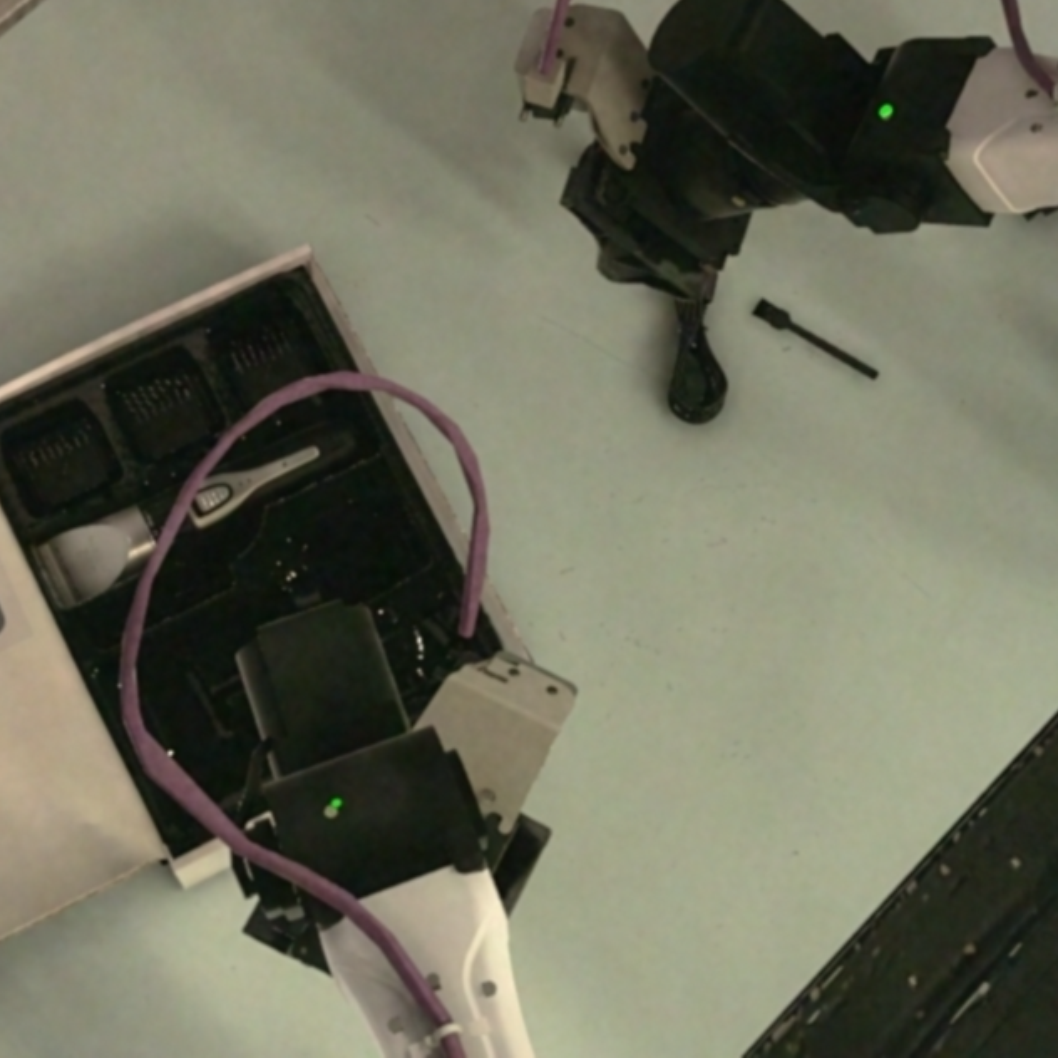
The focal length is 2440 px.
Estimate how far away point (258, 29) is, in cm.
143.6
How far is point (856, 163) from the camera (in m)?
1.116
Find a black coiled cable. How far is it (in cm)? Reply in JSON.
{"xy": [705, 410], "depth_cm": 134.9}
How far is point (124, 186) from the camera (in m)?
1.398
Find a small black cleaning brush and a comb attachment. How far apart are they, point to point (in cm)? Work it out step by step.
Small black cleaning brush: at (777, 315), depth: about 139.0 cm
Comb attachment: at (188, 427), depth: about 130.1 cm
Difference in the image plane: about 32.7 cm
Depth difference = 139.0 - 130.1 = 8.9 cm
Distance = sqrt(difference in the image plane^2 + depth difference^2) = sqrt(32.7^2 + 8.9^2) = 33.9 cm
